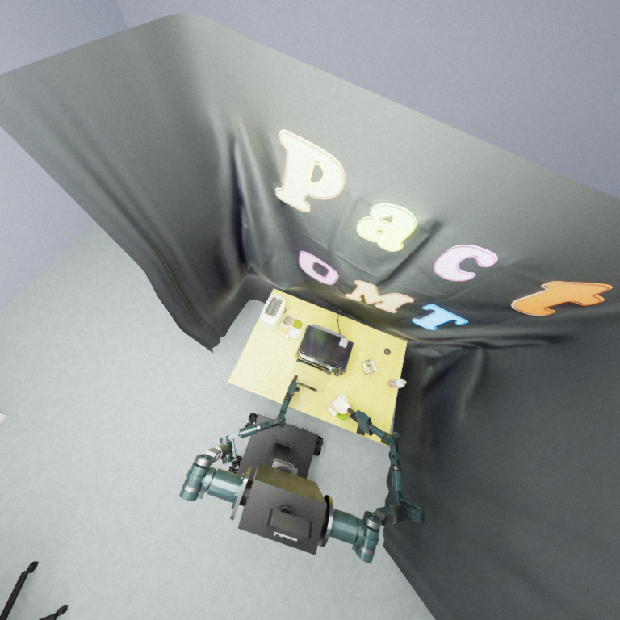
the black toaster oven seen at (315,377) distance from viewpoint:
5 ft
distance camera to point (192,284):
4 ft
greater camera distance (point (195,64), point (370,257)):
point (370,257)
which nearer point (299,291) or point (413,511):
point (413,511)
point (131,439) z-depth:
7 ft
d(the black toaster oven seen at (315,377), point (370,257)):
3 ft
camera depth of point (319,588):
6 ft
